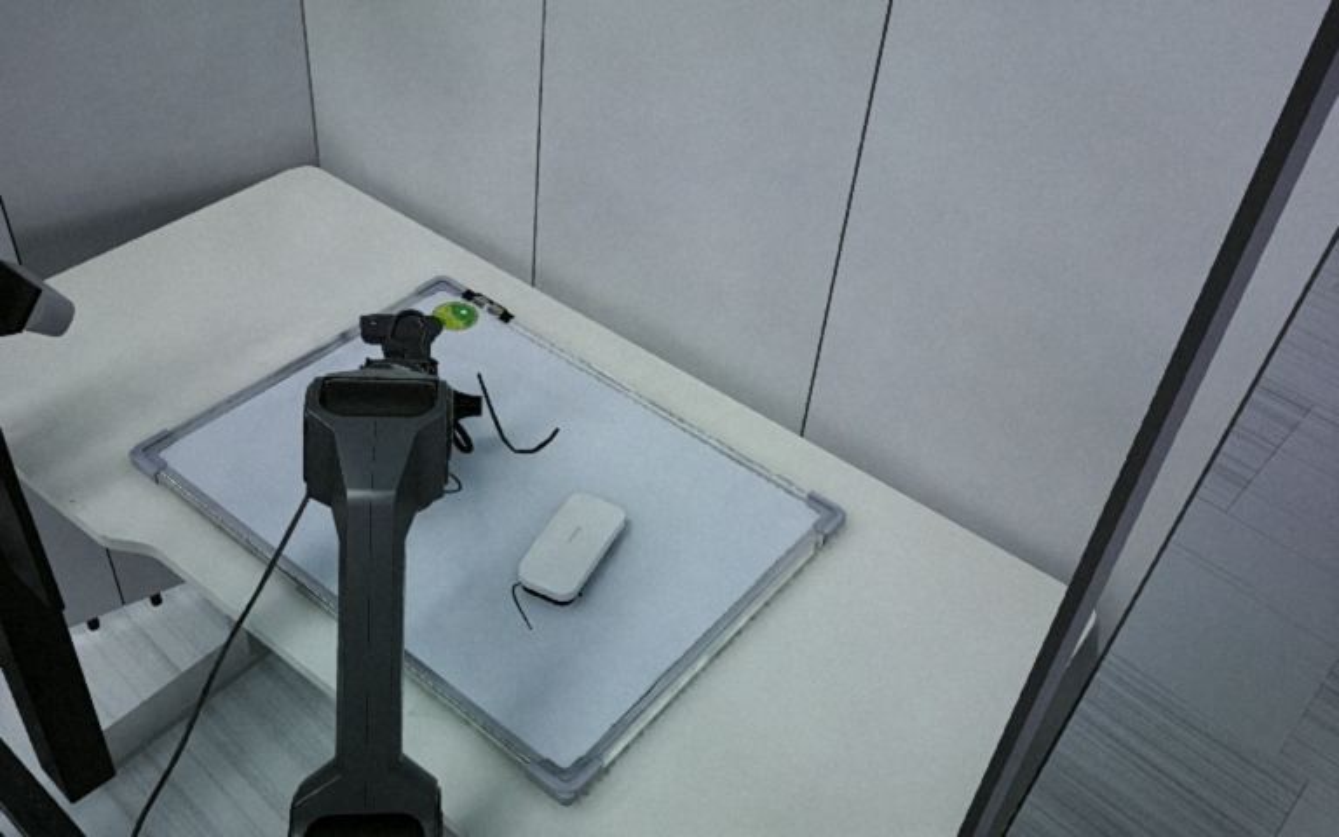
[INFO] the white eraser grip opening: 0.063 m
